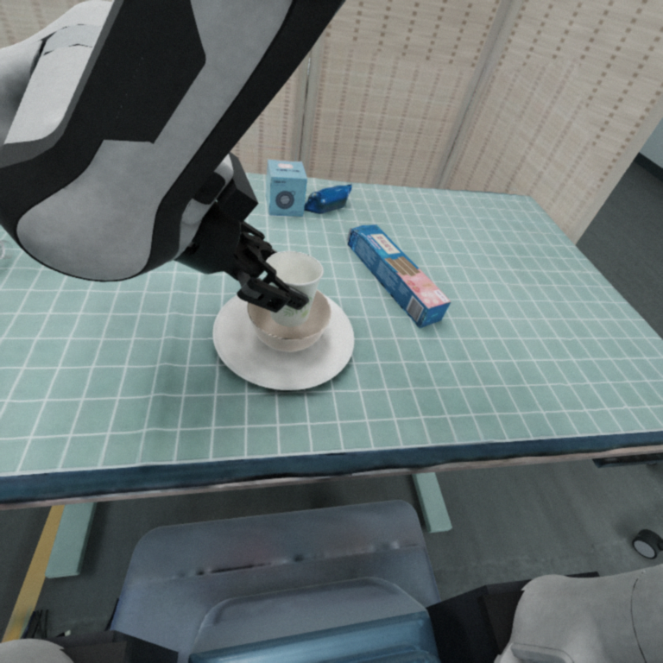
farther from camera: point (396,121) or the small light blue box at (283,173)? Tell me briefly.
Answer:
Looks like point (396,121).
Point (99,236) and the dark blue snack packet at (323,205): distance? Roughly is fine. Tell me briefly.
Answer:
Roughly 65 centimetres.
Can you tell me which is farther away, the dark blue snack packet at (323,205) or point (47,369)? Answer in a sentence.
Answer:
The dark blue snack packet at (323,205), it's more distant.
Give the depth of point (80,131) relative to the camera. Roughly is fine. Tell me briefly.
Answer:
Approximately 17 centimetres.
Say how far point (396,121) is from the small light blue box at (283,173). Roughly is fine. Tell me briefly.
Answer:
Estimated: 57 centimetres.
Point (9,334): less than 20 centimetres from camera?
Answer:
No.
